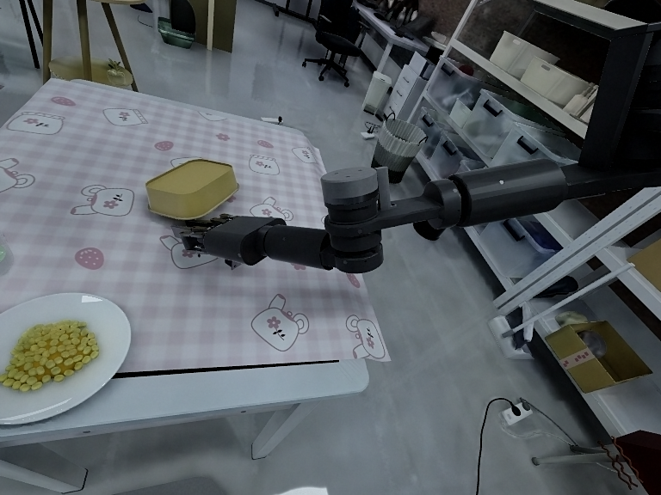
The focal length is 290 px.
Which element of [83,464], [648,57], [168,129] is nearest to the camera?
[648,57]

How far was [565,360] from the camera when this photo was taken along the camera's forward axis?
149.3cm

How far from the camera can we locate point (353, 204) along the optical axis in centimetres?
27.6

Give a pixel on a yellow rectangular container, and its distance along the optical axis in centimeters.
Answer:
[203, 181], 54.1 centimeters

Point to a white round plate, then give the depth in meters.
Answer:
[70, 308], 0.387 meters

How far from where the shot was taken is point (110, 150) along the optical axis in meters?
0.61

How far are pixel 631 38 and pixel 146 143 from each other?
79.8cm

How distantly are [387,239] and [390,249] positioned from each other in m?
0.10

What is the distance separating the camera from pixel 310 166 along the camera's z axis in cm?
83.6

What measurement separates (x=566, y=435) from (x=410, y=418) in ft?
2.88

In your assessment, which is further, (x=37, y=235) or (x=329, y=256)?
(x=37, y=235)

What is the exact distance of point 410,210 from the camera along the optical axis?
0.972 ft

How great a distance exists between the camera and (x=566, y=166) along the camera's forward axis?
33.9 cm

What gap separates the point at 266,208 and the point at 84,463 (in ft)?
3.06

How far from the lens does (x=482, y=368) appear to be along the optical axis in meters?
1.57

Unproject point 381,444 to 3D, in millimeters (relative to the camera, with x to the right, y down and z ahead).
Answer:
(201, 774, 1152)

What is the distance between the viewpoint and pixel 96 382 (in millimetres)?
342

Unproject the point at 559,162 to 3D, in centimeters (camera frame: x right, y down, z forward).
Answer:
(122.1, -45.1, 156.5)

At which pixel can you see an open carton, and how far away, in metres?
(591, 371), 1.392 metres

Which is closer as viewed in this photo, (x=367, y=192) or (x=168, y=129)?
(x=367, y=192)
